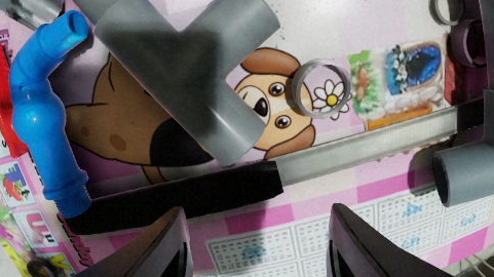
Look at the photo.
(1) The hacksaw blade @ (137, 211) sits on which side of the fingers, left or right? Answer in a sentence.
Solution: To reach the hacksaw blade @ (137, 211), the hand has to go left.
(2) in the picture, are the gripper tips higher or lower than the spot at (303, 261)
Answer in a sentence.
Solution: In the picture, the gripper tips appear higher than the spot at (303, 261).
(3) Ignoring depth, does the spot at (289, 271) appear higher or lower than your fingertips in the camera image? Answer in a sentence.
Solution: In the camera image, the spot at (289, 271) appears lower than the fingertips.
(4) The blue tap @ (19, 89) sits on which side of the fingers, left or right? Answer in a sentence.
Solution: To reach the blue tap @ (19, 89), the hand has to go left.
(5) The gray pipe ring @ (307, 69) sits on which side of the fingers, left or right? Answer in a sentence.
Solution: To reach the gray pipe ring @ (307, 69), the hand has to go right.
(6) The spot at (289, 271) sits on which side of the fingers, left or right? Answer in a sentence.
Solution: To reach the spot at (289, 271), the hand has to go right.
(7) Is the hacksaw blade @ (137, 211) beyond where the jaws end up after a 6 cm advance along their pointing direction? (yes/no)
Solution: no
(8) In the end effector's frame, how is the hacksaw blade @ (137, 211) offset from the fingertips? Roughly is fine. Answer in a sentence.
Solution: In the end effector's own frame, reaching the hacksaw blade @ (137, 211) takes a move of 6 cm to the left, 3 cm down and 4 cm forward.
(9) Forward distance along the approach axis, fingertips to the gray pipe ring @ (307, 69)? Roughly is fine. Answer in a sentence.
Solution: The axial distance from the jaws to the gray pipe ring @ (307, 69) is 5 cm.
